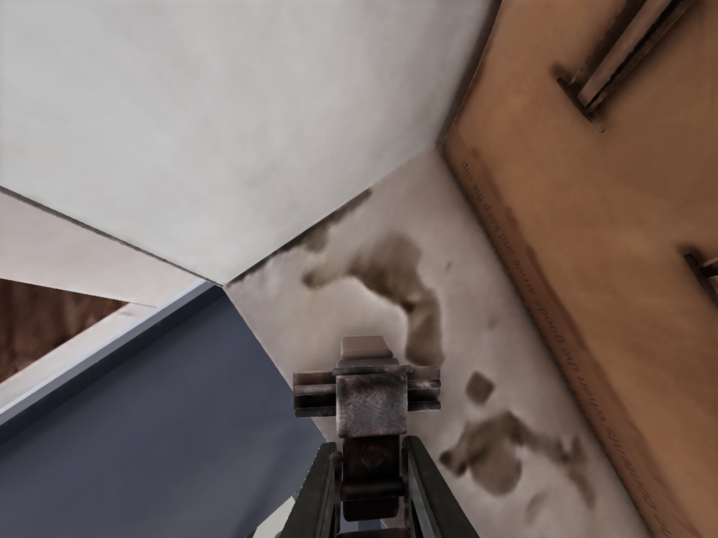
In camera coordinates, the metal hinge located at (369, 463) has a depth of seven centimetres.
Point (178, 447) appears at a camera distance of sixty-nine centimetres.
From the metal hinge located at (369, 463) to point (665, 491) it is twelve centimetres.
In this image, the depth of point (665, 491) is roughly nine centimetres.
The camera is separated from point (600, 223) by nine centimetres.
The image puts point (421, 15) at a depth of eight centimetres.
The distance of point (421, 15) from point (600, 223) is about nine centimetres.
